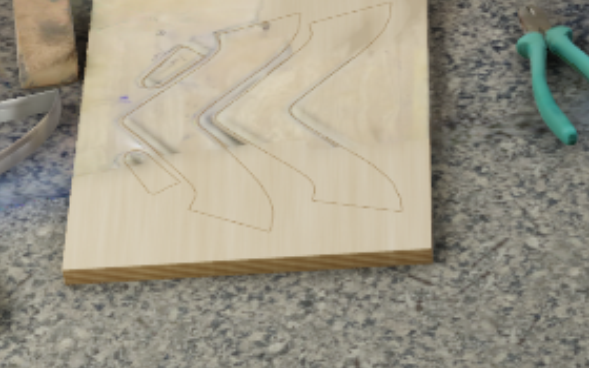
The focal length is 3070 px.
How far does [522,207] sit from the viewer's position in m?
2.256

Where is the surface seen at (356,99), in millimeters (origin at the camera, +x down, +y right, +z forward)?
(-64, 47, 2343)

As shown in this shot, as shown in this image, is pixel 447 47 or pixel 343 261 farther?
pixel 447 47

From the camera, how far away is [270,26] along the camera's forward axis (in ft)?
7.946

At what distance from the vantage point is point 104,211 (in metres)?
2.274

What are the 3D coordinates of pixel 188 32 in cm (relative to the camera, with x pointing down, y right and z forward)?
(-12.0, -8.4, 242.6)

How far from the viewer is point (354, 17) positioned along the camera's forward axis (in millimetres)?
2420

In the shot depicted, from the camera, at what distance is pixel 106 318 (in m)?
2.210

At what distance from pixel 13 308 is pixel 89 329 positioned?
63 millimetres

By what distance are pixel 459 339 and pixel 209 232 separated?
0.212 m

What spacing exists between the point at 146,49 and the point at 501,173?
0.315m

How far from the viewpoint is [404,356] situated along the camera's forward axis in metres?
2.150

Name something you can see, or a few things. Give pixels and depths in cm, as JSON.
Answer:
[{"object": "light wooden board", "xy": [177, 173], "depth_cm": 229.8}, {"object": "brown block", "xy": [45, 32], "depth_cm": 241.8}]

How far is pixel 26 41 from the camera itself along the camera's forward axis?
2.414 meters

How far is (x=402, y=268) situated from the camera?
2219 millimetres

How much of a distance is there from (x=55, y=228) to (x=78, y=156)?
0.065m
